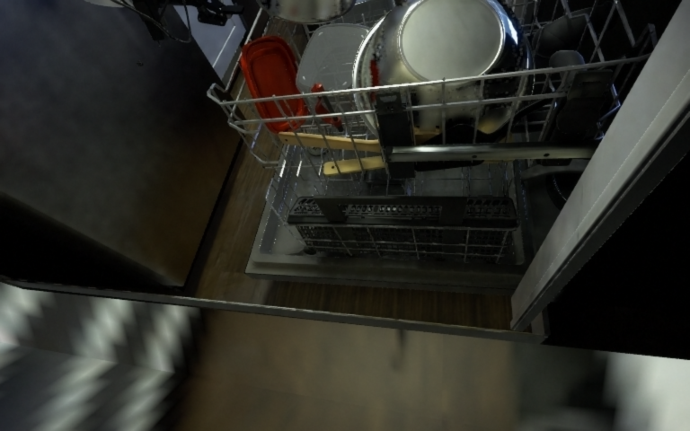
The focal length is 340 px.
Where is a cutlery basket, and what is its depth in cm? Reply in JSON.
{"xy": [331, 205], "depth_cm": 63.2}
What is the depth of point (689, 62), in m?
0.225
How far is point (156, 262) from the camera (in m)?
0.982
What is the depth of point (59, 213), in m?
0.731
